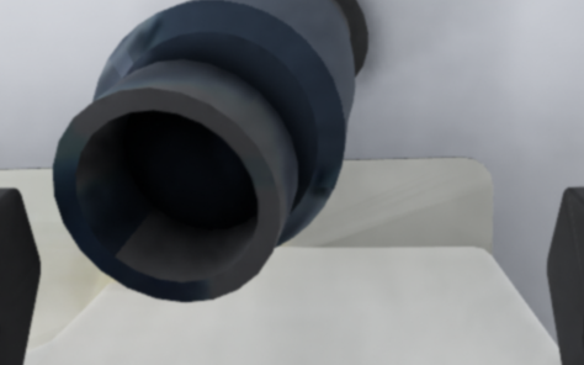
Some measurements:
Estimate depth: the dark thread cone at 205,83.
about 9.9 centimetres

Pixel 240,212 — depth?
about 11.3 centimetres

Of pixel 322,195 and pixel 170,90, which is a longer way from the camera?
pixel 322,195

